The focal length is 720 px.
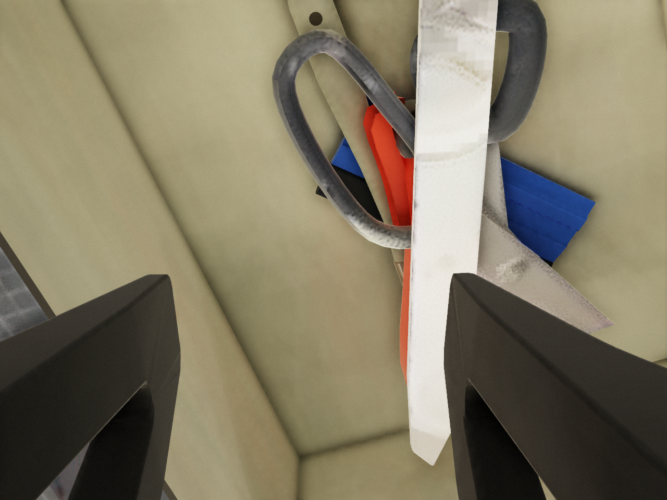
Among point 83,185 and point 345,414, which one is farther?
point 345,414

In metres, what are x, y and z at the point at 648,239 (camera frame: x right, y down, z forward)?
(0.126, -0.004, 0.289)

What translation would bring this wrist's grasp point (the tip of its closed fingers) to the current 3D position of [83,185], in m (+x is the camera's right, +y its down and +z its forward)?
(-0.071, -0.028, 0.120)

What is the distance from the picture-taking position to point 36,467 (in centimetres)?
5.3

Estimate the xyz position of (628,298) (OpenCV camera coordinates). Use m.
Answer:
(0.123, 0.020, 0.302)

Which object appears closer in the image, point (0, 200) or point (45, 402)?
point (45, 402)

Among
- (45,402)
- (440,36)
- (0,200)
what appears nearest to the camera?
(45,402)

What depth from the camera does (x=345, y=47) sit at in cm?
21.4

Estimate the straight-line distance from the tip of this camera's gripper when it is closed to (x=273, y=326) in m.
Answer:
0.215

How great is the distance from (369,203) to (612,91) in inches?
3.76

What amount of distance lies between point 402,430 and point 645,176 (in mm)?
154

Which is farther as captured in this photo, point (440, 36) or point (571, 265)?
point (571, 265)

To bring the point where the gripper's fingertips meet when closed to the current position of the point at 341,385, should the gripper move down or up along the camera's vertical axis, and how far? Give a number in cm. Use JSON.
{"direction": "down", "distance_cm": 5.2}

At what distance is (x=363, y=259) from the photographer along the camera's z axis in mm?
291

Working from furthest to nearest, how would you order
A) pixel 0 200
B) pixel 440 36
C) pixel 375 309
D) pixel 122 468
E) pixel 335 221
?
pixel 375 309
pixel 335 221
pixel 440 36
pixel 0 200
pixel 122 468

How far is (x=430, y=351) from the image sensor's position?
25.7 centimetres

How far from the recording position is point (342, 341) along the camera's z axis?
0.311 metres

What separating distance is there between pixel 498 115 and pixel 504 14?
0.031m

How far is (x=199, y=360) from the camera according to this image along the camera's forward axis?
260mm

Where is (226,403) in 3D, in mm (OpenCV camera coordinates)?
(-40, 58, 274)

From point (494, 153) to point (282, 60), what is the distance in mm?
78

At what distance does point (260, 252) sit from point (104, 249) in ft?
0.273

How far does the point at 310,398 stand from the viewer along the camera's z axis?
0.326 m

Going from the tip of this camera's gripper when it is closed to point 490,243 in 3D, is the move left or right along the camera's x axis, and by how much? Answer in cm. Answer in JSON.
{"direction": "right", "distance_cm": 5.8}

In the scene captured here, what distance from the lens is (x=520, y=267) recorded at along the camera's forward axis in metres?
0.258

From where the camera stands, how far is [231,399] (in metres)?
0.280

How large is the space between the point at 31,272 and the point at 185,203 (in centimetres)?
10.7
